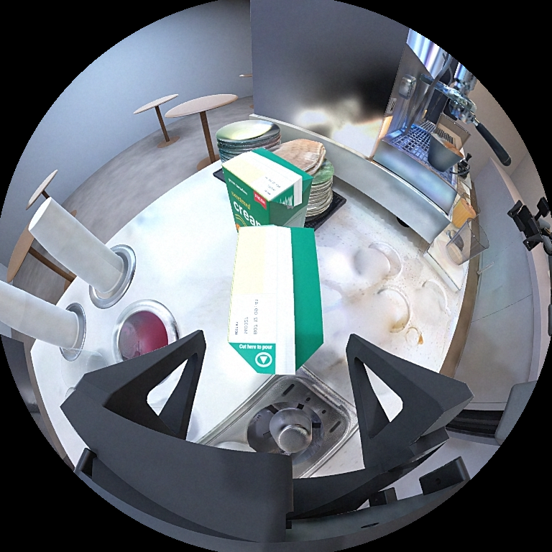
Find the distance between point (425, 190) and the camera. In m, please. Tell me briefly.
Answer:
Approximately 0.25 m.
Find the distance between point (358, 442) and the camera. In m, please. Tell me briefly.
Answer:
Approximately 0.20 m.
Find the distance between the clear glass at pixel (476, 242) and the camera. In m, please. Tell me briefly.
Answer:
Approximately 0.23 m.
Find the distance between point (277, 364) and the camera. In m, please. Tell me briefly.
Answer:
Approximately 0.11 m.
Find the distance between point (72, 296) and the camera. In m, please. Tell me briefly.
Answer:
Approximately 0.28 m.
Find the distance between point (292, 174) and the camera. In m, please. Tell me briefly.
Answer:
Approximately 0.18 m.
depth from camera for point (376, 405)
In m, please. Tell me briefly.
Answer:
0.08 m or so.
